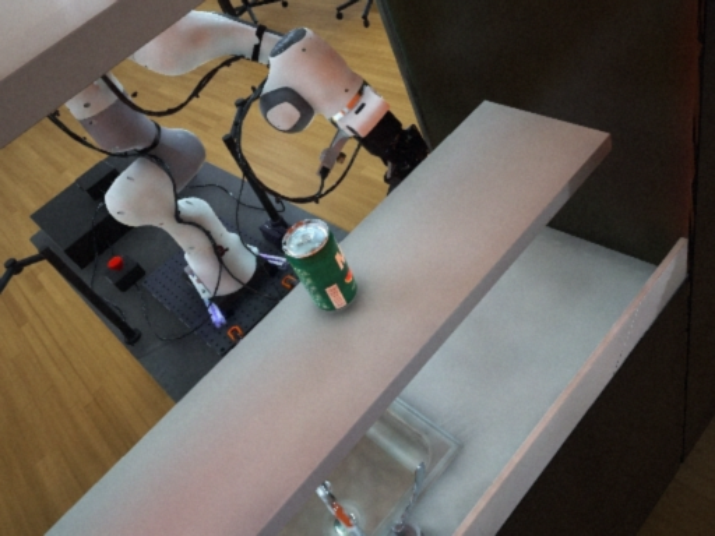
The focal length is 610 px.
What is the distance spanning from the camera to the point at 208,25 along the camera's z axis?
1.01 meters

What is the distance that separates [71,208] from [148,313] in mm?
612

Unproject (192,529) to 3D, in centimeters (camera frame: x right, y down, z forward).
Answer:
(-16.1, 25.5, 59.1)

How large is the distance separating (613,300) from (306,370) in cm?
75.8

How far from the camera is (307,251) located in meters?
0.64

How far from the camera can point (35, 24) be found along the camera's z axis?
348mm

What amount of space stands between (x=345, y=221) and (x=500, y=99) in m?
1.87

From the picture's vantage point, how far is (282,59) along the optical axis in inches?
36.19

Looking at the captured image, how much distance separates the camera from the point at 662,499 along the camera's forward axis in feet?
5.60

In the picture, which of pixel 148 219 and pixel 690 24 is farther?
pixel 148 219

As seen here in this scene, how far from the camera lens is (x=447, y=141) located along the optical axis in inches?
33.29

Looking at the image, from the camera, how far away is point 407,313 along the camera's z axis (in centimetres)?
67.8

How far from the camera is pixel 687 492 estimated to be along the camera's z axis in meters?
1.70

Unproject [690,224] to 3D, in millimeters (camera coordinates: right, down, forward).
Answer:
(597, -79, 1087)

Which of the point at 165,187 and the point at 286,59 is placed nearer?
the point at 286,59

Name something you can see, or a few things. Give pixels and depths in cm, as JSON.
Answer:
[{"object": "green drink can", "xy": [319, 257], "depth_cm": 63.9}, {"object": "faucet handle", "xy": [419, 473], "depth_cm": 98.3}, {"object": "faucet spout", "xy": [342, 518], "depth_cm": 84.8}]

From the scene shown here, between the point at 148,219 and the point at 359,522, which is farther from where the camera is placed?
the point at 148,219

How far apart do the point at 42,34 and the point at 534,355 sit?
3.350 ft
